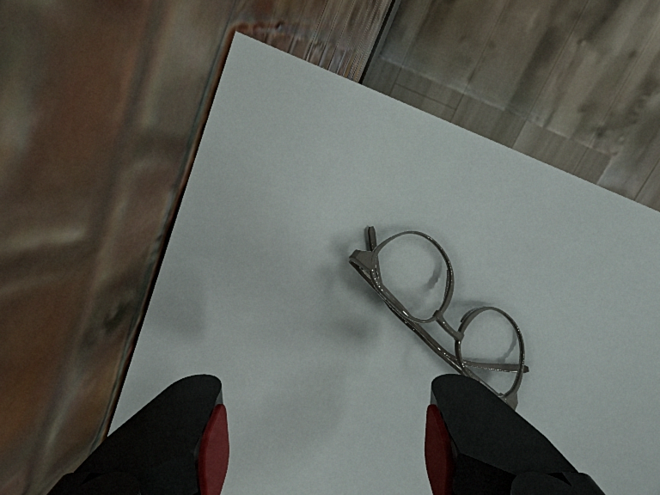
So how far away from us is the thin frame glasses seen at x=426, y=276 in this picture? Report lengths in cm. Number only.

19.3

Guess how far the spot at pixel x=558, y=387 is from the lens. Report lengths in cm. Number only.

21.7

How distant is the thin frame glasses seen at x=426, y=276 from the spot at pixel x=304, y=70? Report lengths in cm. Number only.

14.6

